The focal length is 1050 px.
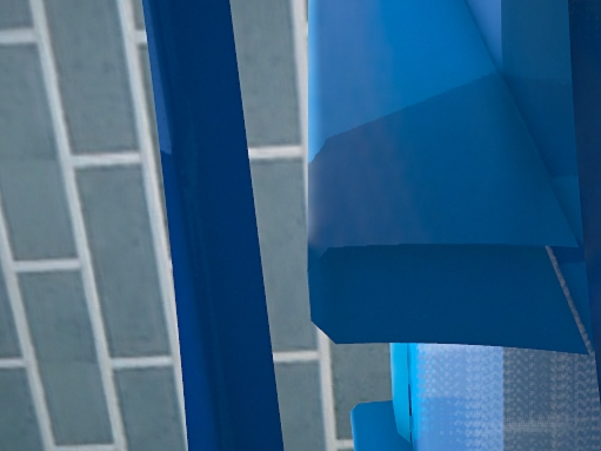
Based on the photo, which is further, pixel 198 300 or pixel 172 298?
pixel 172 298

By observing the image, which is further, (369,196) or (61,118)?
(61,118)

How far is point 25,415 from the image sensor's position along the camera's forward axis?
61.0 centimetres

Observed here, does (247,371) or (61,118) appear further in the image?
(61,118)

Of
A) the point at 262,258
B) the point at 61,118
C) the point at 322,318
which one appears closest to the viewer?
the point at 322,318

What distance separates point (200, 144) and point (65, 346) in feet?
1.917

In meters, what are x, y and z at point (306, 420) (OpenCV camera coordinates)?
(0.003, 0.111, 0.605)

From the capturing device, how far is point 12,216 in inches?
21.60

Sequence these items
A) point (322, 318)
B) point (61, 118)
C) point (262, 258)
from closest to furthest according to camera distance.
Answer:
point (322, 318), point (61, 118), point (262, 258)

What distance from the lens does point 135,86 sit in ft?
1.682

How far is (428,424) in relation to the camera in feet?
0.210

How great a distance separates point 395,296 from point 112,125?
51.5cm

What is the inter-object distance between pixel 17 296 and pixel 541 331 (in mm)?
576

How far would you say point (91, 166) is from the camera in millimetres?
534

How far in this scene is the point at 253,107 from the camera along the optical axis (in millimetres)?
516

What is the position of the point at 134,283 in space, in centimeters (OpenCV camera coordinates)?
(-8.8, 3.1, 56.6)

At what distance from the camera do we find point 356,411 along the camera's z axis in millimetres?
89

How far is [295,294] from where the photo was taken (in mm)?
565

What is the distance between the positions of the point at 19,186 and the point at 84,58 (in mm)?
79

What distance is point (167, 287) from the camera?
0.566 metres

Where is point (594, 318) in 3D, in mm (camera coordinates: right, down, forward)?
(23, 7, 82)

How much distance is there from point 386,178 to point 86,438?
0.621 meters
